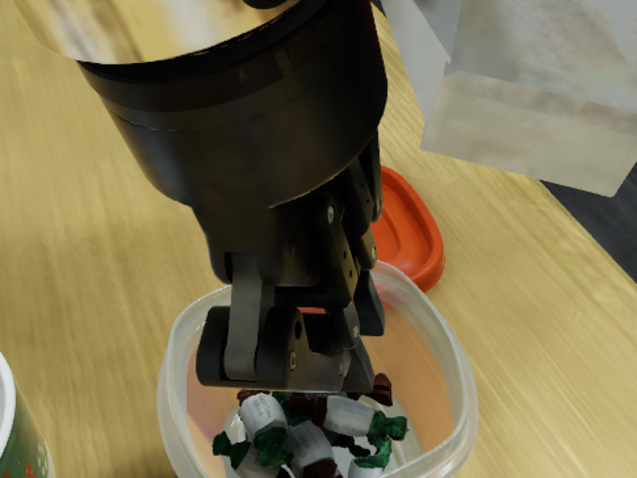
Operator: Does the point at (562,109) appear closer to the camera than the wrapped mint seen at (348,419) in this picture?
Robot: Yes.
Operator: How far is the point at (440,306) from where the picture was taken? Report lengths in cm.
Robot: 44.7 centimetres.
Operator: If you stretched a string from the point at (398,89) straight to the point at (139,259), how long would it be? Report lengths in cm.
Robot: 22.2 centimetres.
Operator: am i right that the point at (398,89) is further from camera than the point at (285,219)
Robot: Yes.
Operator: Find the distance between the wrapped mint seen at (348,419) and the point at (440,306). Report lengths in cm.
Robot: 10.8 centimetres.
